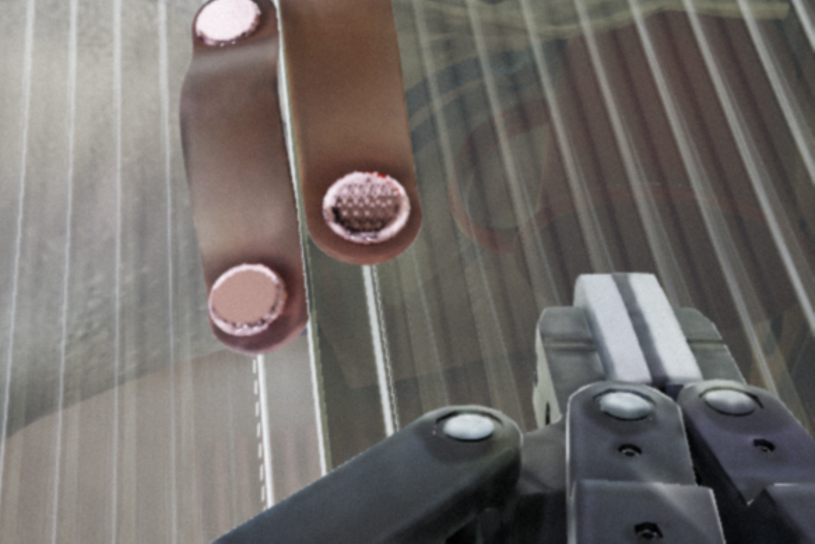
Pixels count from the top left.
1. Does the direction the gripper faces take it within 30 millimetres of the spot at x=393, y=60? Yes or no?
No
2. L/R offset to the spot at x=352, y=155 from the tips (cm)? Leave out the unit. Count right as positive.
-4.0
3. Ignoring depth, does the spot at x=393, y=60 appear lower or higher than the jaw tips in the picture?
Higher
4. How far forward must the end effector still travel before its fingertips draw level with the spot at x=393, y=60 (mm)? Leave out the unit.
44
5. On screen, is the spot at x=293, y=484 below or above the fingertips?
Below
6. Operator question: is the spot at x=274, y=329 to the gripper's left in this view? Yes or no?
Yes
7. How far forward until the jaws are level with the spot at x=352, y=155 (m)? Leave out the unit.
0.036
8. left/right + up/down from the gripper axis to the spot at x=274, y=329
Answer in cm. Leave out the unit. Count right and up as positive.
-5.5, -1.6
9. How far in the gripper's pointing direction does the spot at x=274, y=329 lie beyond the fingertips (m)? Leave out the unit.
0.035
